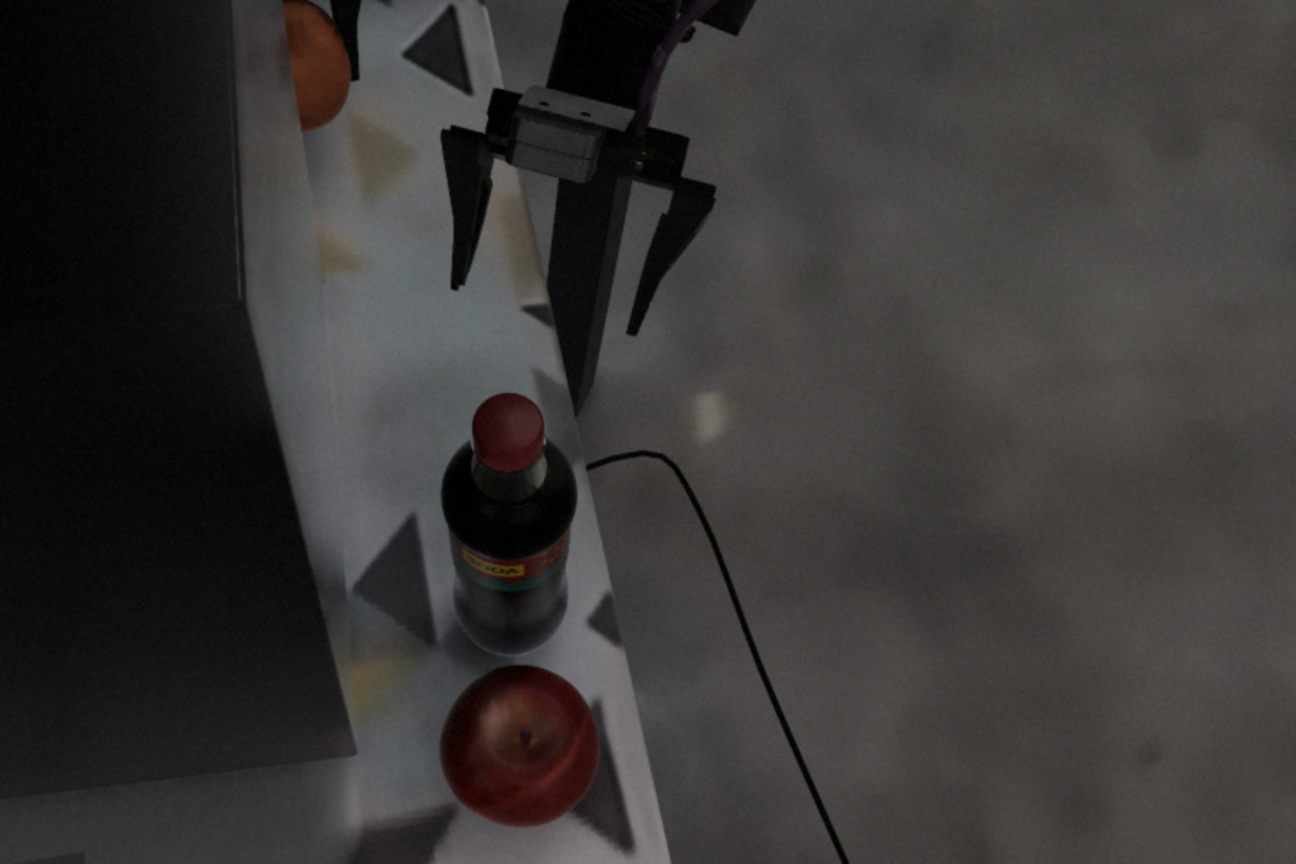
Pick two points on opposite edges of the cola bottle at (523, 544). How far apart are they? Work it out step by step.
True size ≈ 5.8 cm
Endpoints: (450, 548), (568, 543)
Size in the image = √((568 − 450)² + (548 − 543)²) = 118 px
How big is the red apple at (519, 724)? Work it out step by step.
True size ≈ 8.2 cm
Endpoints: (519, 665), (519, 828)
Size in the image = 828 − 665 = 163 px
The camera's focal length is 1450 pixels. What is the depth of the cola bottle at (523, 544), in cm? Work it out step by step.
Distance from the camera = focal length × true size / size in the image = 1450 × 5.8 / 118 = 71.3 cm
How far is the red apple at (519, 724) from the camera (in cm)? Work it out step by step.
Distance from the camera = focal length × true size / size in the image = 1450 × 8.2 / 163 = 72.9 cm
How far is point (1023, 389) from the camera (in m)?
1.816
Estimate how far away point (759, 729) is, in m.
1.599
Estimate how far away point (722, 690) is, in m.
1.616
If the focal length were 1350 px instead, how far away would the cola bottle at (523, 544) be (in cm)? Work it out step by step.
Distance from the camera = focal length × true size / size in the image = 1350 × 5.8 / 118 = 66.4 cm
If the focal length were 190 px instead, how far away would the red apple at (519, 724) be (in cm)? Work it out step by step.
Distance from the camera = focal length × true size / size in the image = 190 × 8.2 / 163 = 9.6 cm
